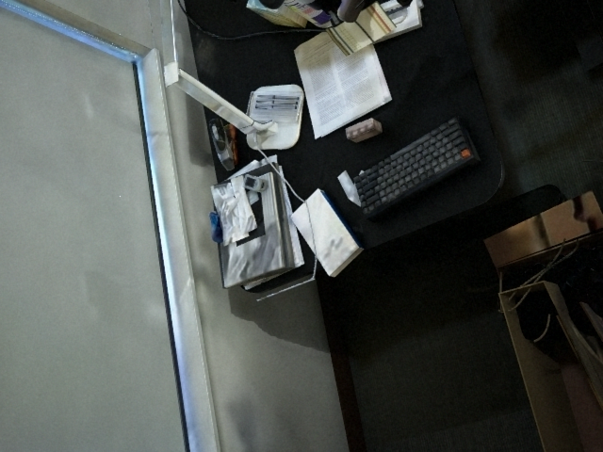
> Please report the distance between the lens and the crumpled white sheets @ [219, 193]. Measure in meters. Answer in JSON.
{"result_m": 2.47}
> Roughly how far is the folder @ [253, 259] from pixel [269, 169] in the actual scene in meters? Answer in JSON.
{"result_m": 0.24}
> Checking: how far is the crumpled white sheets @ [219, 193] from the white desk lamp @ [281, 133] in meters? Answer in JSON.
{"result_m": 0.24}
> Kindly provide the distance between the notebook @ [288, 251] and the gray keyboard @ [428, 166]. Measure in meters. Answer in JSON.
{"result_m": 0.44}
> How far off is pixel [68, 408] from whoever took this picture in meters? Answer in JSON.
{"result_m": 2.08}
